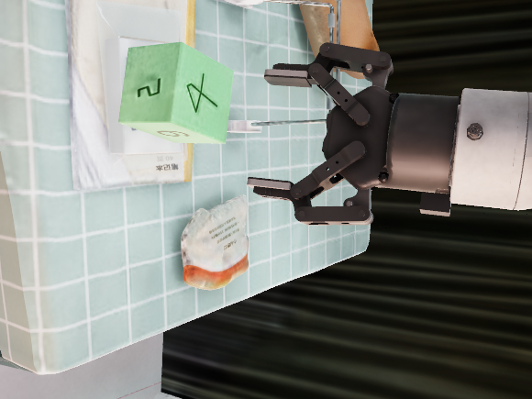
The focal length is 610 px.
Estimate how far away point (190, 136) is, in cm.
53.6
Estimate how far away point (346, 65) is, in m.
0.509
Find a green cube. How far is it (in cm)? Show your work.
Location: (191, 86)
Endpoints: (123, 85), (230, 98)
Apparent span = √((230 − 123)² + (98 − 85)²) = 108 px
True span ≈ 9.4 cm
Depth = focal length × true span ÷ apparent span = 610 × 9.4 ÷ 108 = 53.1 cm
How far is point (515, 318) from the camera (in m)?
1.148
